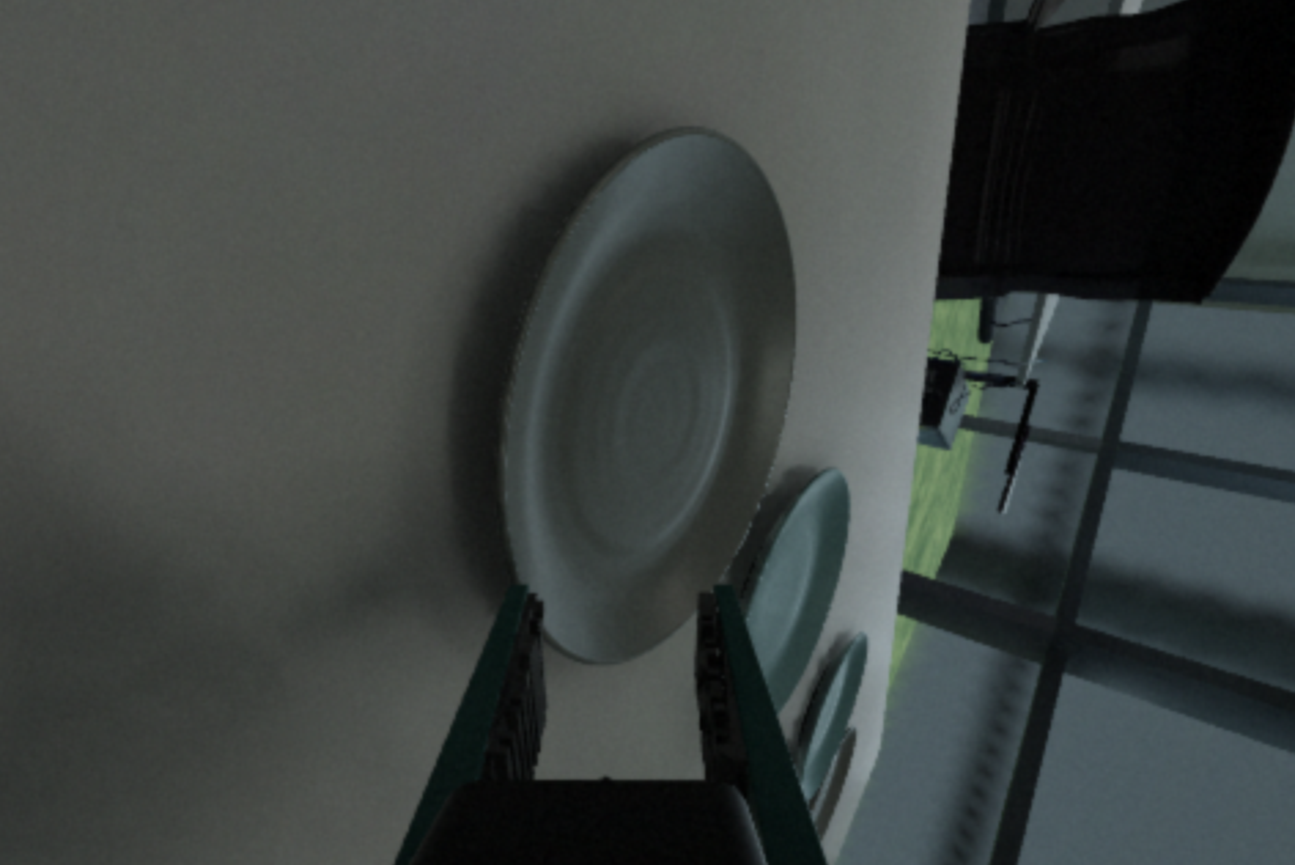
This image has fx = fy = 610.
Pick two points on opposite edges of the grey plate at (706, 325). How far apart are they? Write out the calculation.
True span ≈ 17.2 cm
Opposite edges: (578, 661), (711, 129)
Span in pixels = √((711 - 578)² + (661 - 129)²) = 548 px
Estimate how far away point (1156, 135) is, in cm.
104.9
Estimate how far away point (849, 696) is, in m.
0.708
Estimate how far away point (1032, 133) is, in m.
1.134
